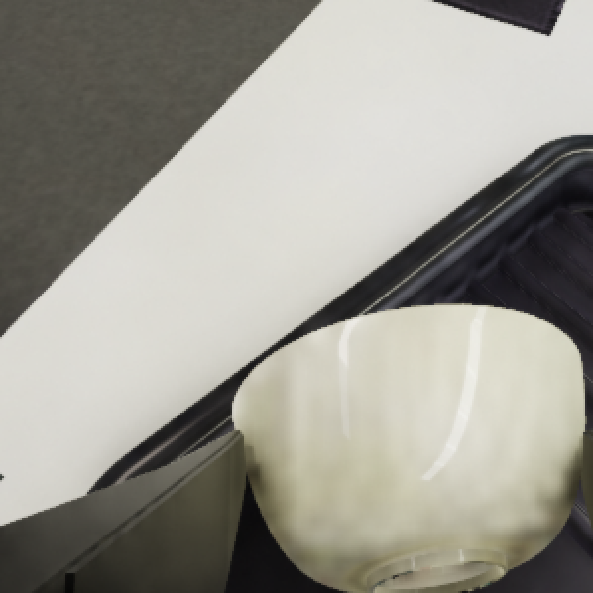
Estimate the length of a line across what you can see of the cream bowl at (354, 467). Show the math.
True span: about 6.7 cm
Edge pixels: (249, 481), (584, 426)
Span in pixels = sqrt((584 - 249)^2 + (481 - 426)^2) = 339 px
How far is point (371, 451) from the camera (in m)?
0.12
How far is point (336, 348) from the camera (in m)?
0.13
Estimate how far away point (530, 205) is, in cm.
24.5
